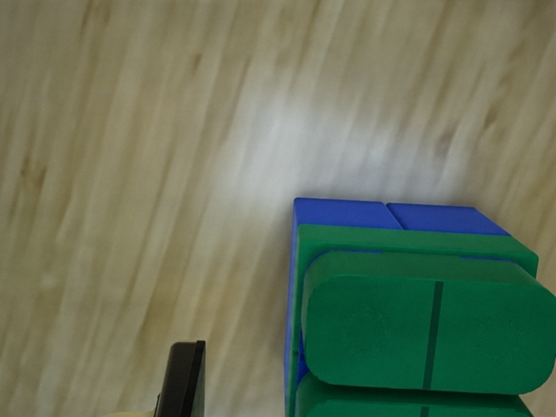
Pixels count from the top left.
| measured depth of the green block located at [368, 316] (centimeters) | 15.4 |
| measured depth of point [516, 356] (centimeters) | 15.6 |
| Euclidean distance point [56, 6] to the green block located at [368, 316] (centimeters) | 14.2 |
| camera depth of point [516, 391] (centimeters) | 15.8 |
| point [0, 359] z-depth (centimeters) | 23.9 |
